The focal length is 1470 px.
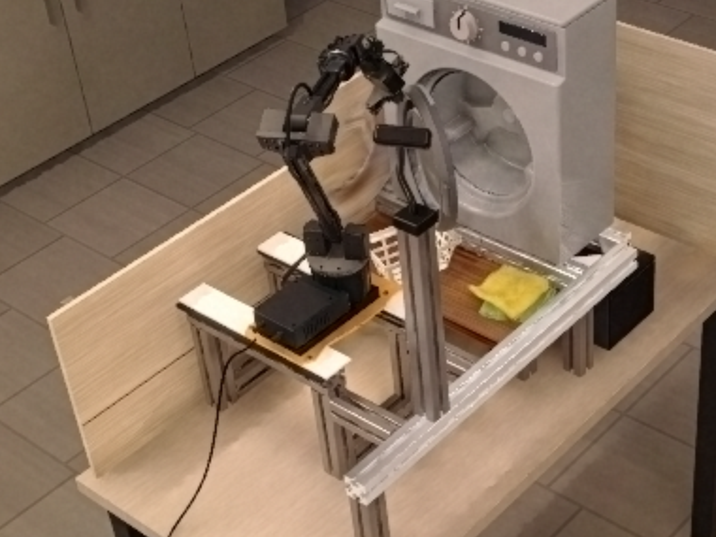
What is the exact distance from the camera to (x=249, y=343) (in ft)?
7.402

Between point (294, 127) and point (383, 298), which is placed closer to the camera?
point (294, 127)

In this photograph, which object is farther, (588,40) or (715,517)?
(715,517)

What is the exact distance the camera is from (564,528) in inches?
124.62

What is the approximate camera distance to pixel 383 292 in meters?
2.307

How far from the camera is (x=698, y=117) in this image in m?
2.548

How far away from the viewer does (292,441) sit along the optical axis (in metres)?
2.394

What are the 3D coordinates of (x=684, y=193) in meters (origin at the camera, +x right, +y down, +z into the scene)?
(0.598, -0.138, 2.657)

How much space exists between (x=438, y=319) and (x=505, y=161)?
1.938ft

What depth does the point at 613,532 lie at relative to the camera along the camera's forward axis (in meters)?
3.141

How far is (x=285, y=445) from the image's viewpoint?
238.9 cm

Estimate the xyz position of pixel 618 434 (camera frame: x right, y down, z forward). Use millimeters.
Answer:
(608, 387, 3385)

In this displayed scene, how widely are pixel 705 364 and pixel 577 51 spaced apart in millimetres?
847

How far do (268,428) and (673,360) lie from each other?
58.08 inches

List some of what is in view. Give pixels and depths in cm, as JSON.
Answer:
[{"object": "washing machine", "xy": [554, 93], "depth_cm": 223.2}, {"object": "yellow cloth", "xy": [505, 296], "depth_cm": 240.6}]

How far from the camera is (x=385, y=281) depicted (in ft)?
7.654

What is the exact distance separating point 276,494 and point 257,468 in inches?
2.80
